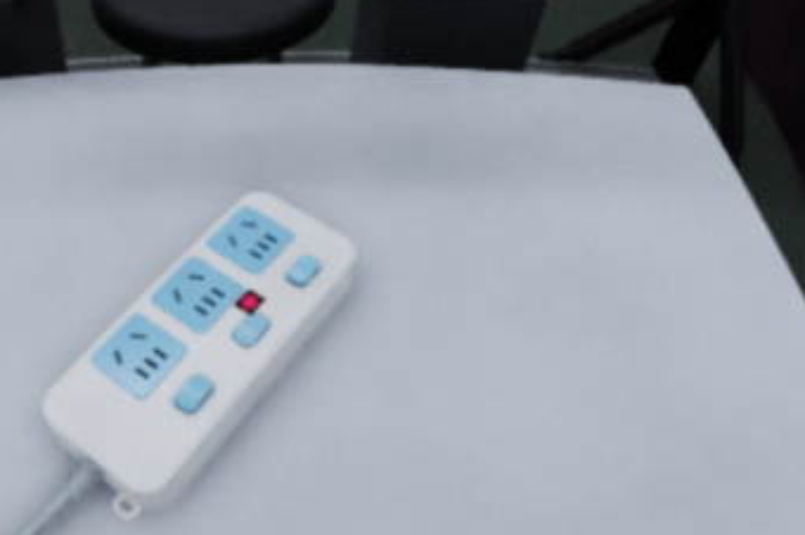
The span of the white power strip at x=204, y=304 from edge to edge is 7.5 cm.
